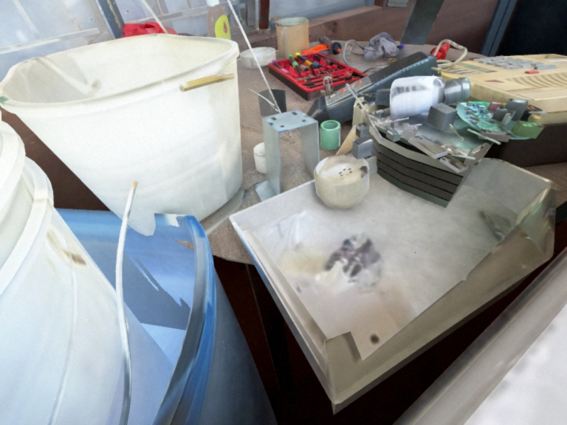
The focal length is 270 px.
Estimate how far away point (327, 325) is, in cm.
21.4
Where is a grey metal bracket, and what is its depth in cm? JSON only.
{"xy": [289, 119], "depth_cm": 29.4}
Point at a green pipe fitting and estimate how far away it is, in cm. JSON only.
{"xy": [334, 141], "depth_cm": 38.8}
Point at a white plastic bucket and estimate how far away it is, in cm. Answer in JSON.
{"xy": [122, 98], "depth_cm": 18.5}
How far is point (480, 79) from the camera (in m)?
0.335
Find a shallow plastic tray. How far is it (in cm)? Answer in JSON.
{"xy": [367, 273], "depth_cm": 24.3}
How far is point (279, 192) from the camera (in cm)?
32.2
